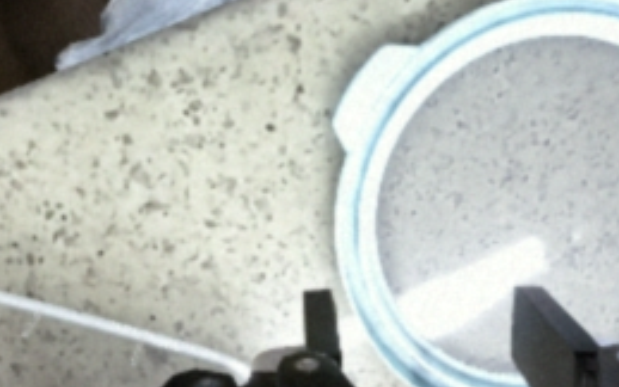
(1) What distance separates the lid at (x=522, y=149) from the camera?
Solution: 25.7 cm
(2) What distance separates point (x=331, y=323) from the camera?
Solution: 14.1 cm
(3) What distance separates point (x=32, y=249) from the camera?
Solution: 24.5 cm
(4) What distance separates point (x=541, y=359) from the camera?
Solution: 14.3 cm
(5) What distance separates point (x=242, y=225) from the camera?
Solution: 25.4 cm
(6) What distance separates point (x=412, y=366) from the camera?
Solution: 27.2 cm
